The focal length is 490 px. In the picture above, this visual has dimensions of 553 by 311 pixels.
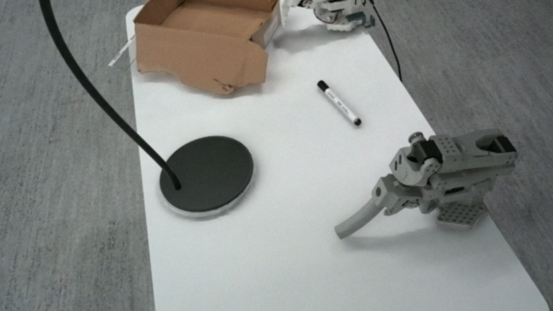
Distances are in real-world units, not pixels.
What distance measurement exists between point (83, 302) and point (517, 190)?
1498 millimetres

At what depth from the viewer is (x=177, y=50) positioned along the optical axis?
1137mm

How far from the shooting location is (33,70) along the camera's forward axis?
8.259 feet

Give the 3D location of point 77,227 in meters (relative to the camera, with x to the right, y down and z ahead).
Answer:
(-0.708, 0.260, 1.857)

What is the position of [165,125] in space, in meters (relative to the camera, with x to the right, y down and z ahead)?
(-0.228, -0.063, 1.051)

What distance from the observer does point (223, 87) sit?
3.526 ft

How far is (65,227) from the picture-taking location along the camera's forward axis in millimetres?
1868

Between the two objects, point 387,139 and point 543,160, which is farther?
point 543,160

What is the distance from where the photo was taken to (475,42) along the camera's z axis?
2.173 meters

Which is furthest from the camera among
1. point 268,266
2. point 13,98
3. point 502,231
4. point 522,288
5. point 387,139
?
point 13,98

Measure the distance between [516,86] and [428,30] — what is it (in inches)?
20.48

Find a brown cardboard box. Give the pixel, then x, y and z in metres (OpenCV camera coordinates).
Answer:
(171,36), at (-0.238, -0.274, 1.155)

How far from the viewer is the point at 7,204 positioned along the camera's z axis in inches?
78.11

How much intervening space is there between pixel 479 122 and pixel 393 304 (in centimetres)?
134.8

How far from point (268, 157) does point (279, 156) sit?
0.022 m

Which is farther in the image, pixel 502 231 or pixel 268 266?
pixel 502 231

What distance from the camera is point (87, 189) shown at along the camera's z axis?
196.8 centimetres

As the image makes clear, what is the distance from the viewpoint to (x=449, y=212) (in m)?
0.785
